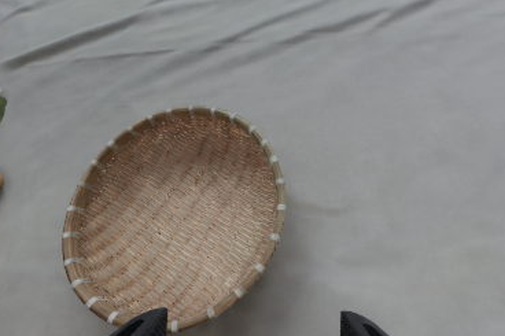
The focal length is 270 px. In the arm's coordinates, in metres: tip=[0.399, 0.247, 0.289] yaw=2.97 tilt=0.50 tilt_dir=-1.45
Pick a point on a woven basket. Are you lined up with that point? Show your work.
Woven basket: pixel (73, 221)
Where the gripper would land: (293, 305)
Gap right in the image ≈ -0.270 m
Gap up in the image ≈ 0.083 m
Image right, in the arm's axes = (cos(yaw), sin(yaw)) = (cos(2.97), sin(2.97)) = (-0.985, 0.171)
Image up, in the arm's axes = (-sin(yaw), cos(yaw)) = (-0.171, -0.985)
Move = gap right × image right + gap up × image up = -0.270 × (-0.985, 0.171) + 0.083 × (-0.171, -0.985) = (0.252, -0.128) m
New position = tip + move = (0.399, 0.247) + (0.252, -0.128) = (0.651, 0.119) m
Length of the move = √(0.252² + (-0.128)²) = 0.283 m
Lined up (within 0.02 m)? 0.283 ≥ 0.02, so no
